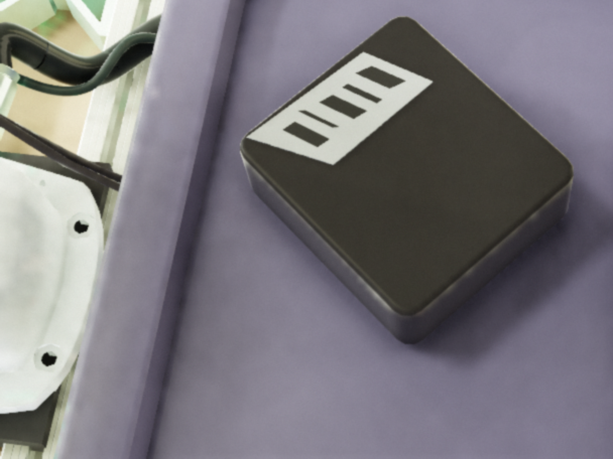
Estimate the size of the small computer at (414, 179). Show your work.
True size ≈ 11.5 cm
Edge pixels: (316, 78), (503, 270)
Size in pixels = √((503 - 316)² + (270 - 78)²) = 268 px
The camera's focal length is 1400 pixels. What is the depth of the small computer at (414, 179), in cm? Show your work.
Depth = focal length · true size / size in pixels = 1400 · 11.5 / 268 = 60.1 cm
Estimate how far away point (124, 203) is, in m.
0.614
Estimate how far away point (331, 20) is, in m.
0.664
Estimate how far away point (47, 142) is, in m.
0.730
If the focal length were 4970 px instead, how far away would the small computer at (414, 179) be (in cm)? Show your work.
Depth = focal length · true size / size in pixels = 4970 · 11.5 / 268 = 213.3 cm
